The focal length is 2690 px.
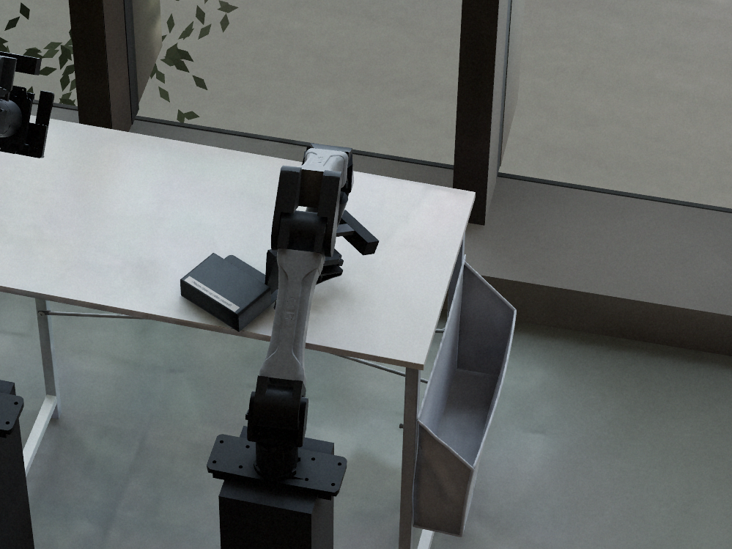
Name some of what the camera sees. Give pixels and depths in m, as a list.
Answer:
- black holder (228,303): 4.251 m

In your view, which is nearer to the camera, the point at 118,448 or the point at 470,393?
the point at 470,393

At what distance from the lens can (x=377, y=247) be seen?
439.8cm

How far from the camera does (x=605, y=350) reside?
5275 millimetres

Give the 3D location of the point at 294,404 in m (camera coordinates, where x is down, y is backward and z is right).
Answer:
(0.188, -3.874, -0.102)

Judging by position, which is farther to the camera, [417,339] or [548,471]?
[548,471]

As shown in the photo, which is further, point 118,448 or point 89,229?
point 118,448

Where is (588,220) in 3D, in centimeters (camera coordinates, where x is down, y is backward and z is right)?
(-10.7, -536.5, 44.4)

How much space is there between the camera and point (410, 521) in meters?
4.515

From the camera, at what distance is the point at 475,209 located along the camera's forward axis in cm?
532.5

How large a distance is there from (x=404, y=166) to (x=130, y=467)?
2.904ft

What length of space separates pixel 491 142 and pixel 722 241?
1.683 feet

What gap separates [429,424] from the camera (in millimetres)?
4515

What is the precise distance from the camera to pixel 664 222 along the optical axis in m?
5.365

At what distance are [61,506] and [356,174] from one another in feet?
3.072

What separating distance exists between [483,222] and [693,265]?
1.390 feet

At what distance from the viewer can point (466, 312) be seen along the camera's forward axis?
4.662m

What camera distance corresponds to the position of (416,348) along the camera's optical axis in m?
4.243
